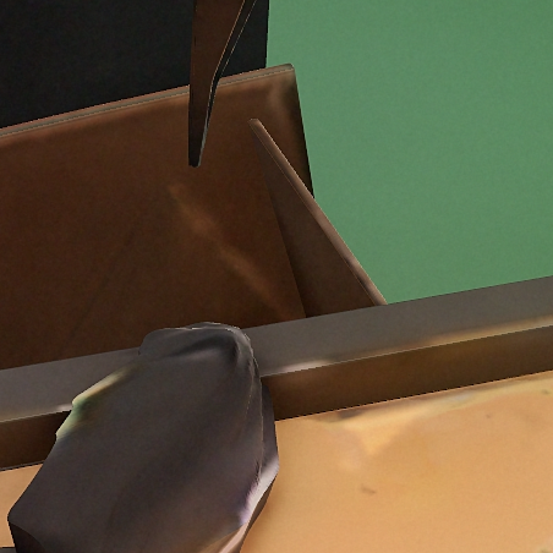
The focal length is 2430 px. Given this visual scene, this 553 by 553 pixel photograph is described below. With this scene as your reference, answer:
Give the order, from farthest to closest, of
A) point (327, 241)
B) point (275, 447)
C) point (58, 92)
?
1. point (58, 92)
2. point (327, 241)
3. point (275, 447)

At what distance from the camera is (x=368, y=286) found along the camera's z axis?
0.901 m

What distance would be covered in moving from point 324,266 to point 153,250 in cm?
9.6

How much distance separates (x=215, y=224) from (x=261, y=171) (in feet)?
0.096

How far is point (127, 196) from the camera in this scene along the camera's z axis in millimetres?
1003

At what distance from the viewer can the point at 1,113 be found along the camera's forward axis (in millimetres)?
1157

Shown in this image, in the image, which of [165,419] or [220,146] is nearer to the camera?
[165,419]

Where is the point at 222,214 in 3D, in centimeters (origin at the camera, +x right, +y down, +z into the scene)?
(-2.3, -2.6, 102.6)

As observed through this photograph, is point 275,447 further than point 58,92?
No

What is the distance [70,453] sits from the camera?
683 millimetres

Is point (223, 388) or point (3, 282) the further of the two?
point (3, 282)

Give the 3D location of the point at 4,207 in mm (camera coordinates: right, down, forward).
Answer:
(-110, -28, 980)

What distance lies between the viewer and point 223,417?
701 mm

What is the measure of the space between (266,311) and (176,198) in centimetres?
7.4

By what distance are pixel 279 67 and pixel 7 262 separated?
0.138m

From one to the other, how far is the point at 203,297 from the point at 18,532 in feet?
1.257

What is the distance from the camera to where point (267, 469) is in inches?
28.02

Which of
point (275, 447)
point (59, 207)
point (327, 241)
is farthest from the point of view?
point (59, 207)

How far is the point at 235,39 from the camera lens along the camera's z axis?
794 mm

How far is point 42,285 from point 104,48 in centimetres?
18.6

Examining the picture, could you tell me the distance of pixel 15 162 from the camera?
0.973 metres

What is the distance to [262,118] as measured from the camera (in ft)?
3.323

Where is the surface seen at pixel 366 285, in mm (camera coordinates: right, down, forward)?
(33, 3, 901)
